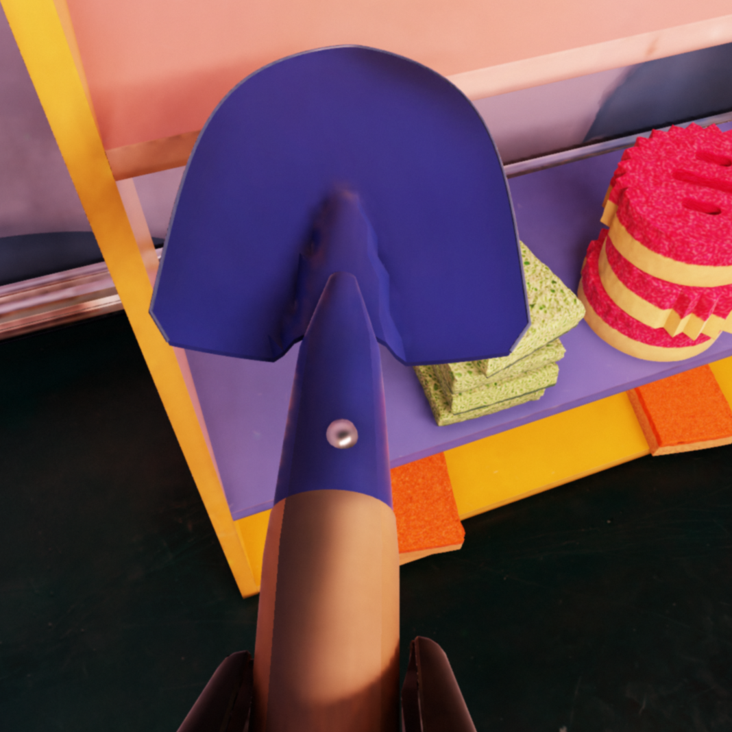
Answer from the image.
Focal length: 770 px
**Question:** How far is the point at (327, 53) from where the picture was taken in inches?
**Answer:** 7.2

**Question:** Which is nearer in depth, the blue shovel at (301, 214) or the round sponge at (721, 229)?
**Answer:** blue shovel

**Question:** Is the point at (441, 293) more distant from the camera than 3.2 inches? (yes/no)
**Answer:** Yes.

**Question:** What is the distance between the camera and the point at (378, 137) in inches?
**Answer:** 6.6

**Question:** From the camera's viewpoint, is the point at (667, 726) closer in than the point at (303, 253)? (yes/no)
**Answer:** No.

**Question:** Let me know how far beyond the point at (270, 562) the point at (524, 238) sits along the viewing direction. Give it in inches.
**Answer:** 18.3

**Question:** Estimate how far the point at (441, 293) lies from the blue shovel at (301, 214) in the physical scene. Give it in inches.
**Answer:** 1.3

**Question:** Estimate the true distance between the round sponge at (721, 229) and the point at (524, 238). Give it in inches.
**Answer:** 6.6

